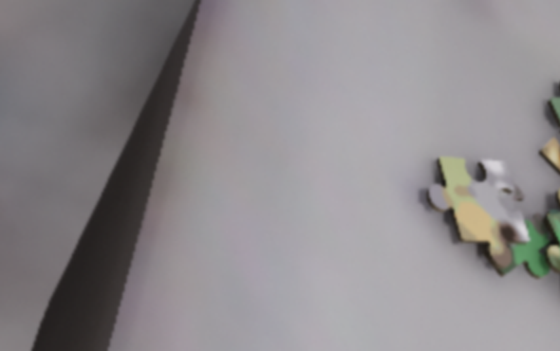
Question: how far away is the surface at (385, 204) from the camera in this shot
No need to be exact. Reply in plain English.
Answer: Seen from the camera, the surface at (385, 204) lies at a depth of 26 centimeters.

Question: In this picture, how far from the camera is the surface at (531, 149)? No need to be exact. Reply in plain English.
Answer: The distance between the camera and the surface at (531, 149) comes out to 30 centimeters.

Question: Can you tell if the surface at (358, 303) is more than 20 centimeters away from the camera?
Answer: yes

Question: The surface at (438, 318) — depth? No need to be exact. Reply in plain English.
Answer: The depth of the surface at (438, 318) is 25 centimeters.

Question: Tell me if the surface at (487, 56) is beyond 20 centimeters from the camera.
Answer: yes

Question: depth from camera for the surface at (465, 267)
No need to be exact. Reply in plain English.
Answer: From the viewpoint of this photo, the surface at (465, 267) is 26 centimeters away.

Question: the depth at the surface at (514, 134)? No need to be exact. Reply in plain English.
Answer: The distance between the lens and the surface at (514, 134) is 30 centimeters.

